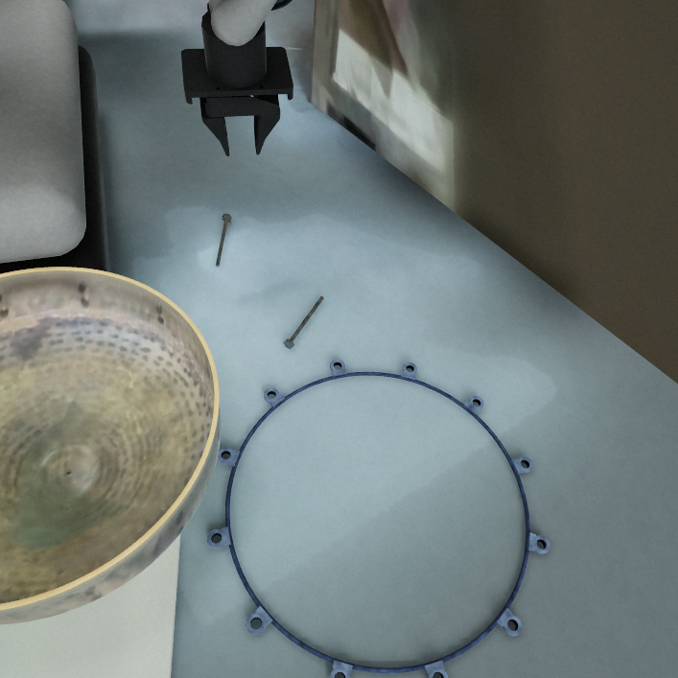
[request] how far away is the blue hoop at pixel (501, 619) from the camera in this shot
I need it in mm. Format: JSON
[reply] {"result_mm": 571}
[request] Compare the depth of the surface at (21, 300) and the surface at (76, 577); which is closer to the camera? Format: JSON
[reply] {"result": "surface at (76, 577)"}
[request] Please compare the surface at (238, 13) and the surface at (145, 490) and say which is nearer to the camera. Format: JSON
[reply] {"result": "surface at (238, 13)"}
